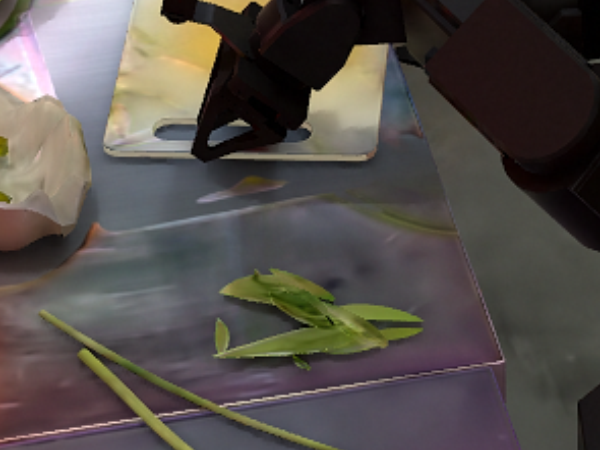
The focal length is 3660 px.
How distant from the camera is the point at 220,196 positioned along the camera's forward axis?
278.4 centimetres

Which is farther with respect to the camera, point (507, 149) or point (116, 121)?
point (116, 121)

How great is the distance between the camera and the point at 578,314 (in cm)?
397.5

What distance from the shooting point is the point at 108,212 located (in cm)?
277.5

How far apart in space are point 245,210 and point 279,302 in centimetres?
12.4

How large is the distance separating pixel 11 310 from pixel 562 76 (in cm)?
47.0

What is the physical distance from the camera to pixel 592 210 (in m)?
2.48

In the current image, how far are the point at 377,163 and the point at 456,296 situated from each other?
0.17 m

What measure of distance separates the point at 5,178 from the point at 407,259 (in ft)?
1.07

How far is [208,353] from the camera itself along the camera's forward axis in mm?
2641

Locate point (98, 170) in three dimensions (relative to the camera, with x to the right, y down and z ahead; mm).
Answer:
(-155, -42, 2817)

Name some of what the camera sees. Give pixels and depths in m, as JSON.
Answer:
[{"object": "long green vegetable stalk", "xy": [98, 371], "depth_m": 2.621}]

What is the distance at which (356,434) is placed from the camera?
2.56m

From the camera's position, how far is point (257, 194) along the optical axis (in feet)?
9.13

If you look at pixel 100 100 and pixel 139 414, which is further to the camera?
pixel 100 100

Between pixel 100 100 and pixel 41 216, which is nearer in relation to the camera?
pixel 41 216

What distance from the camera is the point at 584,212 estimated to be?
2.48m

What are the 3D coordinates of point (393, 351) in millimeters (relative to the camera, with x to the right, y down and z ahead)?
(67, 91, 2633)
